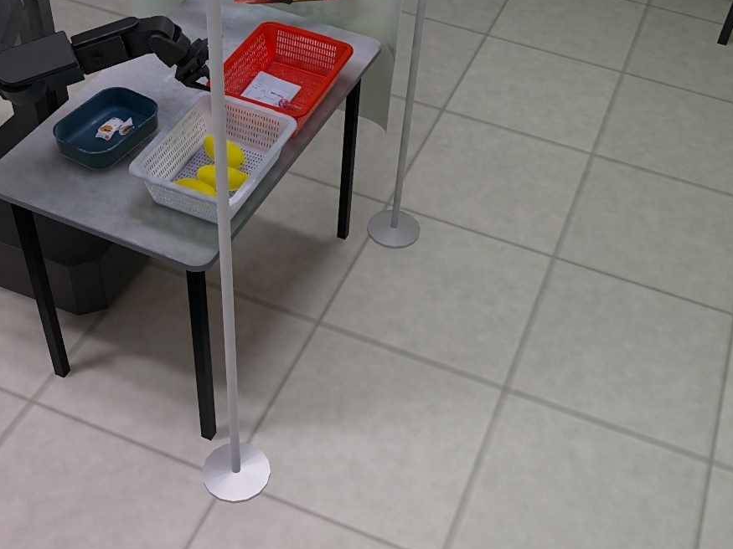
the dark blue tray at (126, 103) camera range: 7.9 ft
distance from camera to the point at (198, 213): 7.1 ft
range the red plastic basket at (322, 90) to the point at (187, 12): 2.1 ft
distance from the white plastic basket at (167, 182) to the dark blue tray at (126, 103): 1.4 ft
